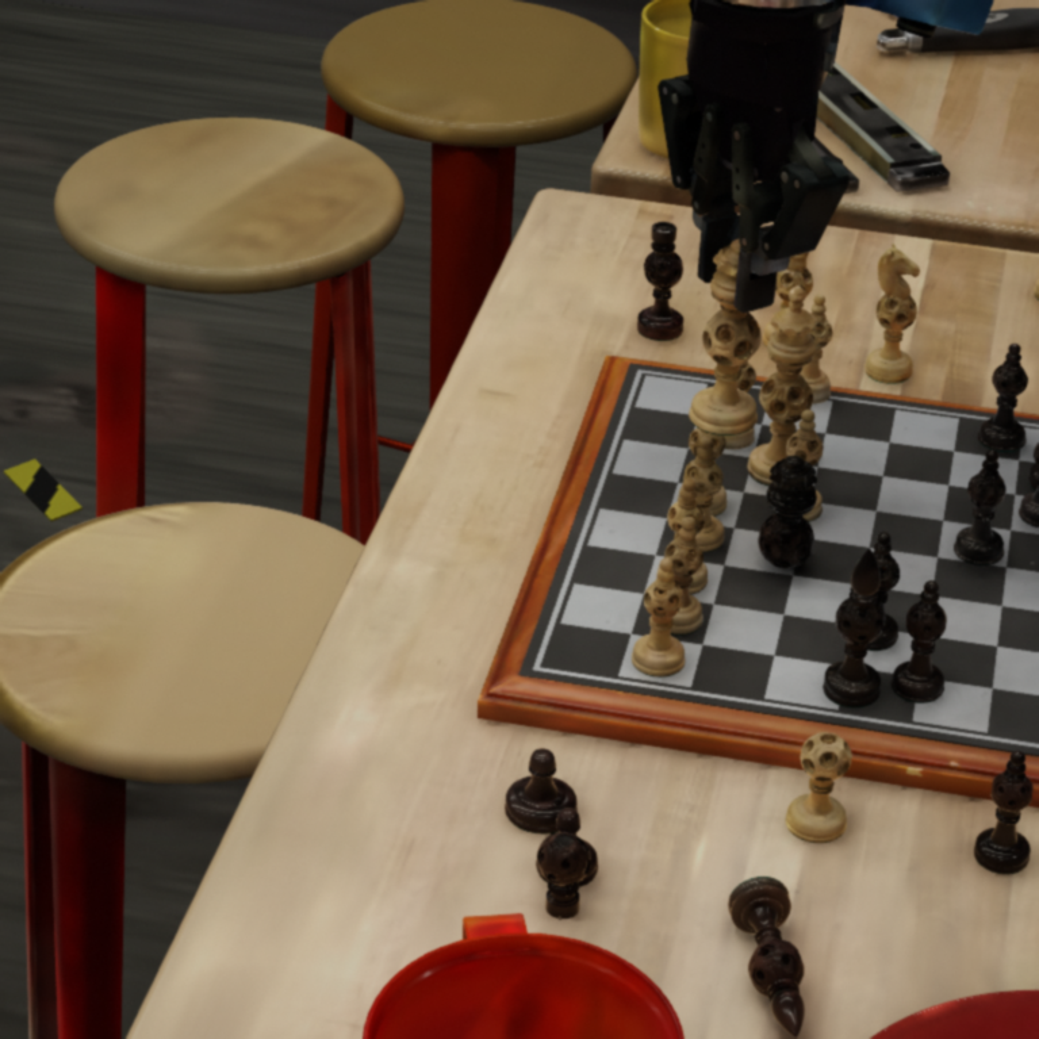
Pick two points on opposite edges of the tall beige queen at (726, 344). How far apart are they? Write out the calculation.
Real size ≈ 10.6 cm
Endpoints: (722, 435), (731, 243)
Size in pixels = √((731 - 722)² + (435 - 243)²) = 192 px
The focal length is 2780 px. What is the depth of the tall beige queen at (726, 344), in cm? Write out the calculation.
Distance = focal length × real size / size in pixels = 2780 × 10.6 / 192 = 153.5 cm
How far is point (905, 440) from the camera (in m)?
1.70
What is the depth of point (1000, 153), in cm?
208.3
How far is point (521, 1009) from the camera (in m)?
1.24
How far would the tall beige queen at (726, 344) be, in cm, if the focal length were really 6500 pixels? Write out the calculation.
Distance = focal length × real size / size in pixels = 6500 × 10.6 / 192 = 358.9 cm
